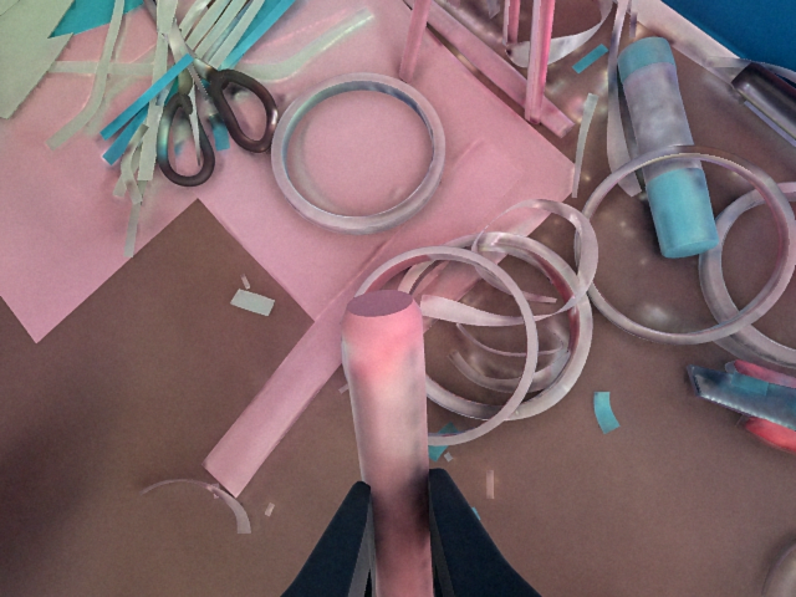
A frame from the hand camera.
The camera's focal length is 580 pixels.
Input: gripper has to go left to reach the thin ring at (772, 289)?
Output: no
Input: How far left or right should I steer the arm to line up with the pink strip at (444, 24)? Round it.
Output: right by 1 inch
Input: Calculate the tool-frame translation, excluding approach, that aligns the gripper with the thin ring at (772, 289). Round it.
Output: right by 6 inches, down by 1 inch
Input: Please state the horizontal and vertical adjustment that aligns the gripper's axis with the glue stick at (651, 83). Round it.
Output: right by 5 inches, up by 2 inches
